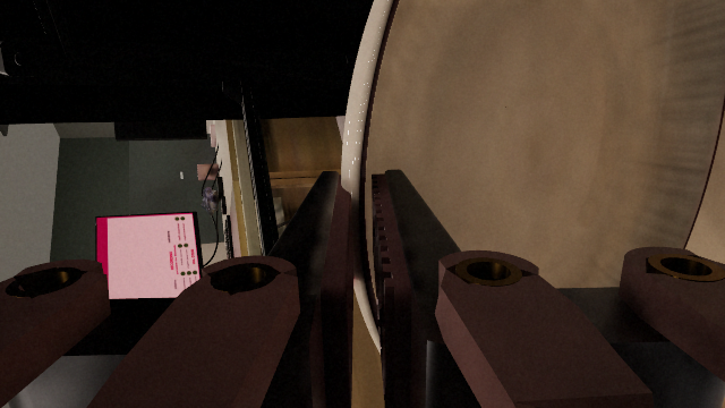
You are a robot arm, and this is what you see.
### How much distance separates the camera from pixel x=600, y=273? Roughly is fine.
0.2 m.

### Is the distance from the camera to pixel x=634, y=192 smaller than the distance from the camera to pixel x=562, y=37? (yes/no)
No.

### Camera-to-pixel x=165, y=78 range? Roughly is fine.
1.2 m.

